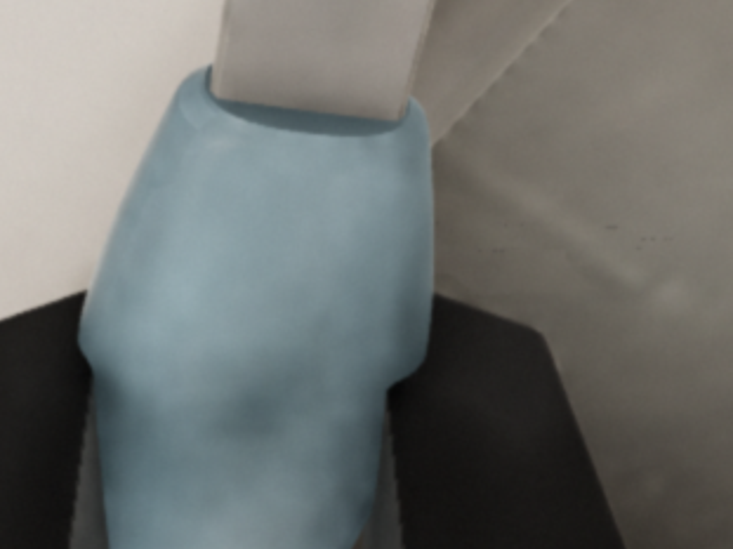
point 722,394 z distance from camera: 27.2 centimetres
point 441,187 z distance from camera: 24.9 centimetres
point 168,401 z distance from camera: 11.0 centimetres
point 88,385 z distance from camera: 10.9 centimetres
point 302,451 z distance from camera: 11.3 centimetres
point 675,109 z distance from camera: 24.5 centimetres
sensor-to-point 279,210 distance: 10.0 centimetres
